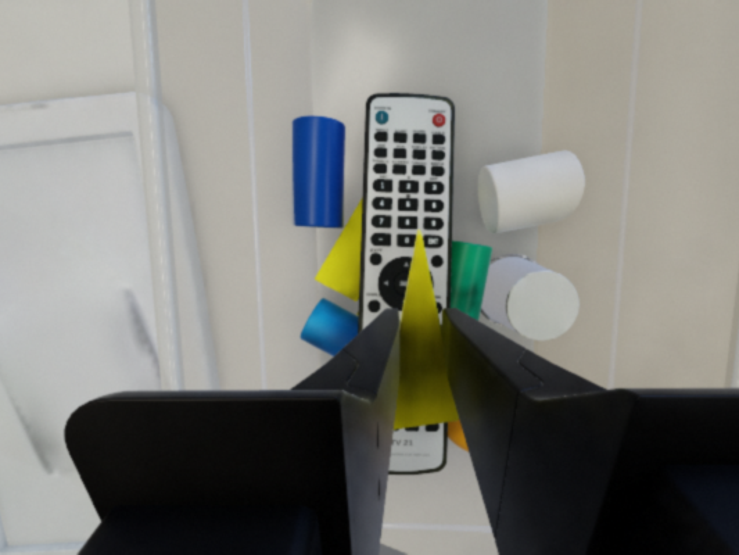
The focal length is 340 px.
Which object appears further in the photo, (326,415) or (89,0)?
(89,0)

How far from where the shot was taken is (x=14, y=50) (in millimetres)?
234

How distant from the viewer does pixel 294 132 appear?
0.195 meters

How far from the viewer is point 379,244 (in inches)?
7.26

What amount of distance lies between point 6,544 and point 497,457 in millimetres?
402

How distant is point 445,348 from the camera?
0.099 m

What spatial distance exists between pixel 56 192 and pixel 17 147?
35 millimetres

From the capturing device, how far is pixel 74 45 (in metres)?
0.230

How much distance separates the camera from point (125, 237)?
0.778 ft

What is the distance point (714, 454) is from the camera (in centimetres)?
3.3

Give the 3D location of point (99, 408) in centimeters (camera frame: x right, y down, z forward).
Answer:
(-2.6, 1.3, 3.5)

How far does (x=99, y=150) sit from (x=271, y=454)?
0.894 ft

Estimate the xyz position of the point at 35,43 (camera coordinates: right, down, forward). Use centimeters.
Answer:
(-21.2, -15.0, 23.2)

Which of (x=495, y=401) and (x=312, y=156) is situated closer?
(x=495, y=401)

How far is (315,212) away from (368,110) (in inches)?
2.49

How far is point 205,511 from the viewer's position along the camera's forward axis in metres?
0.039
